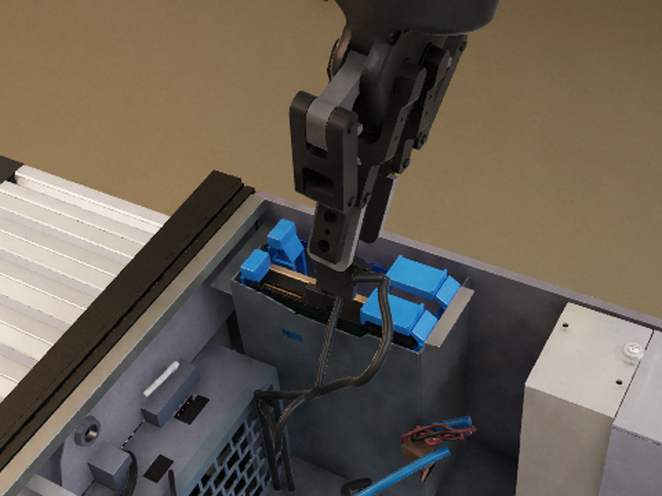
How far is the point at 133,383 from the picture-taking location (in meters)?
0.549

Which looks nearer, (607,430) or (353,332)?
(607,430)

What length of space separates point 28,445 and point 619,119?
1.946 meters

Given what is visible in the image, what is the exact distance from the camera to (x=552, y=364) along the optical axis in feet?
1.624

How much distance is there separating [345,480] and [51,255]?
1.116 ft

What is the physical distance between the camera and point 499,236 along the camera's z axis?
198.6 centimetres

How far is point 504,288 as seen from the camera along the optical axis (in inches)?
21.41

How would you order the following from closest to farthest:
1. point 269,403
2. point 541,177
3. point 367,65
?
point 367,65, point 269,403, point 541,177

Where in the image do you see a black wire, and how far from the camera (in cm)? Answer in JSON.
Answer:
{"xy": [386, 313], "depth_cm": 46.7}

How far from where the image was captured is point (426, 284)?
0.537m

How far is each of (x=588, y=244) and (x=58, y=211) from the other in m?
1.305

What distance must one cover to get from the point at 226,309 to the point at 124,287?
0.085 m

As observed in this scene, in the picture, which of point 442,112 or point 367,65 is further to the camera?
point 442,112

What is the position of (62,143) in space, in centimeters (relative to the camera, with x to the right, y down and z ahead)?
(-62.6, -24.3, 232.3)

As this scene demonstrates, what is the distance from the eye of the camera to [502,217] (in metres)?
2.025

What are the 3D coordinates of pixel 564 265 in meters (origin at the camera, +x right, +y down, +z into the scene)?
(0.443, 0.033, 1.915)

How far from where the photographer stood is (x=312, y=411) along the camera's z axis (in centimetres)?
60.5

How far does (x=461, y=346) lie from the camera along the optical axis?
57.7 cm
